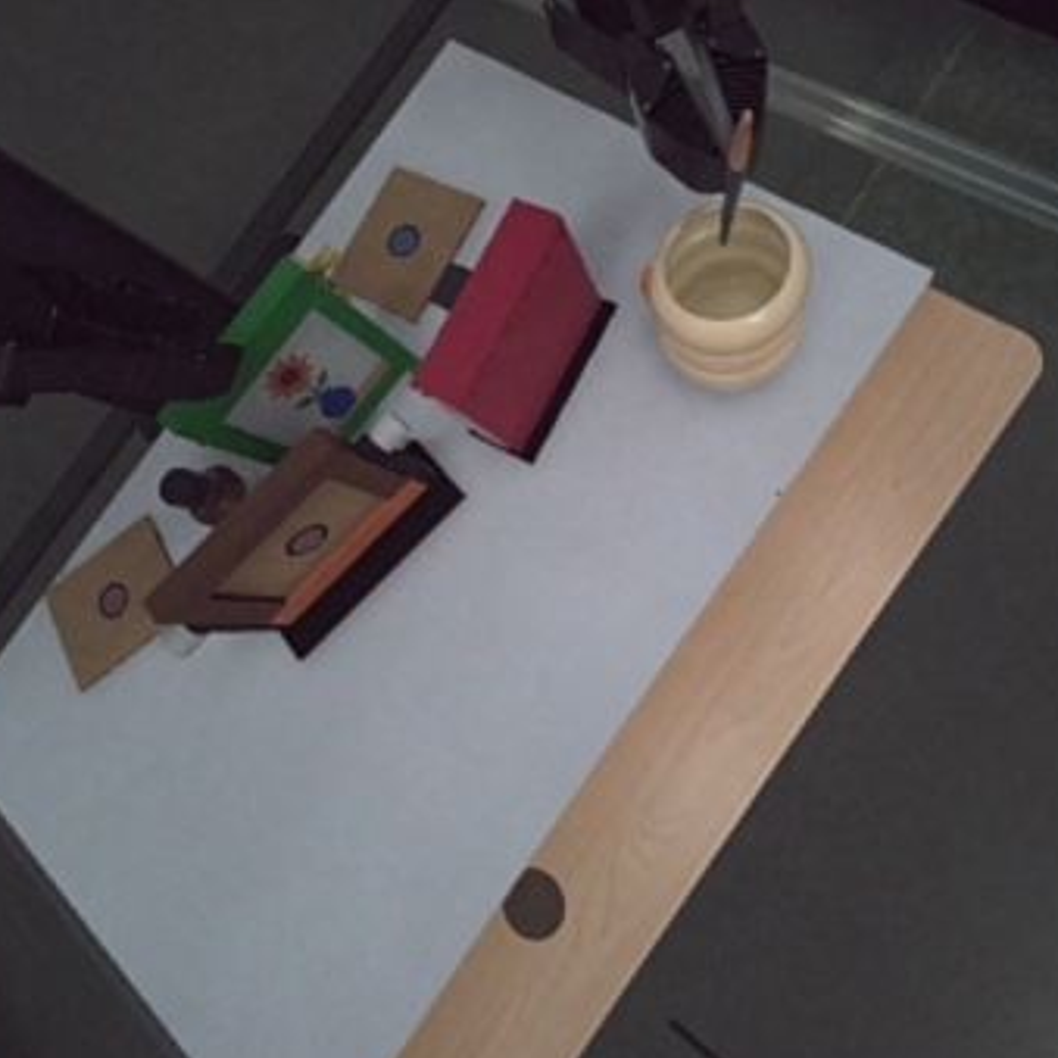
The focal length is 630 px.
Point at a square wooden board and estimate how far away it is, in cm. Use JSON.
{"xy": [110, 610], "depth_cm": 56.1}
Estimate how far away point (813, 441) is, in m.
0.46
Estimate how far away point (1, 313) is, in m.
0.27
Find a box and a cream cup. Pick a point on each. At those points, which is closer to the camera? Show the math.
Box: pixel (507, 360), depth ≈ 42.4 cm
Cream cup: pixel (759, 323), depth ≈ 38.5 cm
Compare the depths: 38.5 < 42.4
Closer to the camera: cream cup
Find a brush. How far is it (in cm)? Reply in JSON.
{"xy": [741, 135], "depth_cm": 24.0}
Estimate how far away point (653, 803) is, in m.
0.46
